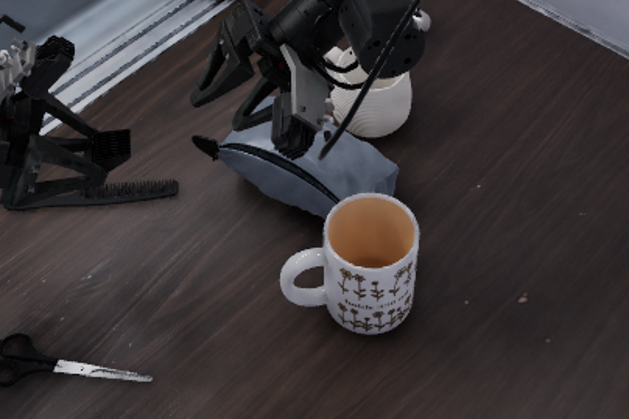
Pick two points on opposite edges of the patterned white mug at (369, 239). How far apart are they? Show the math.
Physical size: about 13.0 cm
Endpoints: (333, 315), (391, 196)
Apparent size = sqrt((391 - 333)^2 + (315 - 196)^2) = 132 px
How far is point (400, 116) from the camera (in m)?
1.10
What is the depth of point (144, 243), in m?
1.02
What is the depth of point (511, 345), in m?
0.94
